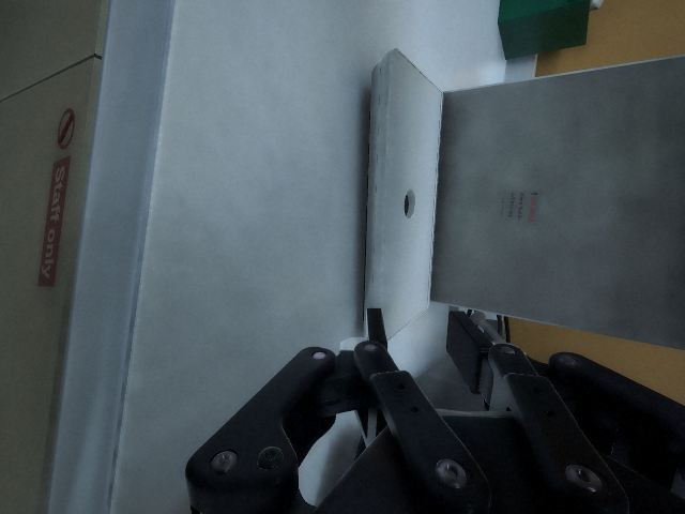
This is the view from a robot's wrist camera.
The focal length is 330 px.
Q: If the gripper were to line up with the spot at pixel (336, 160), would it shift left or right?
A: left
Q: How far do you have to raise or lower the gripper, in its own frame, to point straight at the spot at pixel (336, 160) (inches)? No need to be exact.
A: 3 in up
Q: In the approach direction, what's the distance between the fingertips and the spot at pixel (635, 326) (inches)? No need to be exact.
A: roughly 2 in
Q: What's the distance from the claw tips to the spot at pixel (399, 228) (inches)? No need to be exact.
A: roughly 3 in
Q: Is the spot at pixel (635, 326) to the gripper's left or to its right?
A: right
